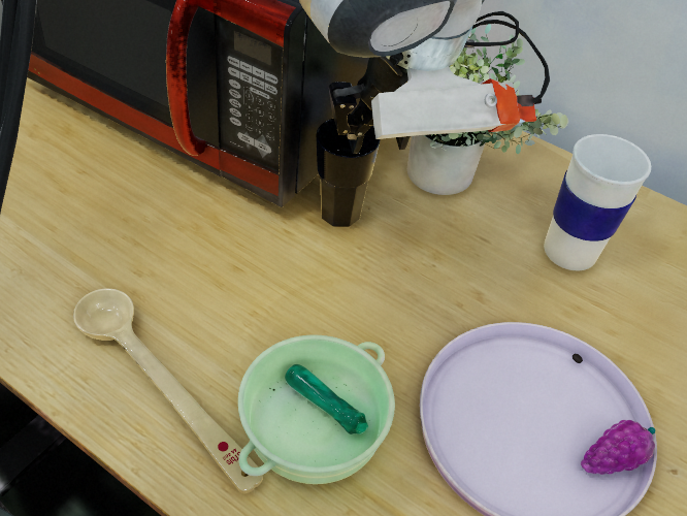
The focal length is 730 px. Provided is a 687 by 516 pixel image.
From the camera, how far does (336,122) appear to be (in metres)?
0.770

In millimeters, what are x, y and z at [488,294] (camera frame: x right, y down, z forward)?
(179, 45, 908)

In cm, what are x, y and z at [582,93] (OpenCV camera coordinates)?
(35.6, -24.5, 110.1)

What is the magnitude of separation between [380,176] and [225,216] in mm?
228

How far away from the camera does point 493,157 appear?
3.559 ft

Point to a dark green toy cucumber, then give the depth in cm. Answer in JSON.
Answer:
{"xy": [357, 426], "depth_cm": 74.7}

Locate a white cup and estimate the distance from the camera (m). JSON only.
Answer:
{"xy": [577, 231], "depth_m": 0.889}

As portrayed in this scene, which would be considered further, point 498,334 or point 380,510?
point 498,334

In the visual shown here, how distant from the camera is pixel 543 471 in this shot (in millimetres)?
752

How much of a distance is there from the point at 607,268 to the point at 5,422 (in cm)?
133.8

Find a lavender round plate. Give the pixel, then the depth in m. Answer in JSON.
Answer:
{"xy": [506, 427], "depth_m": 0.783}

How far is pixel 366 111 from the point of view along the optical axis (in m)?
0.779

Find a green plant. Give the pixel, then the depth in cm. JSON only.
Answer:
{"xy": [434, 154], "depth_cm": 97.1}

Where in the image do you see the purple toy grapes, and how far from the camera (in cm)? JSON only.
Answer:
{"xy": [615, 455], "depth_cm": 73.5}

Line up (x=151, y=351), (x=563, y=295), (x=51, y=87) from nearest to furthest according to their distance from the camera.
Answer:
(x=151, y=351) < (x=563, y=295) < (x=51, y=87)

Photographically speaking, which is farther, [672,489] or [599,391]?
[599,391]

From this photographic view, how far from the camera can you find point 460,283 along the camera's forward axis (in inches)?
36.10

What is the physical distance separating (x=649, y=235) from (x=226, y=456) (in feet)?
2.089

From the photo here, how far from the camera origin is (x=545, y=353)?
2.793 feet

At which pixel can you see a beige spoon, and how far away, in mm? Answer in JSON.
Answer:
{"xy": [93, 319], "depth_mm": 834}

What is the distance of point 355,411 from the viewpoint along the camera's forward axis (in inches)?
29.73

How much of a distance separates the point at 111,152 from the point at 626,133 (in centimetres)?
75.1

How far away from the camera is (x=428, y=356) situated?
84.0 cm
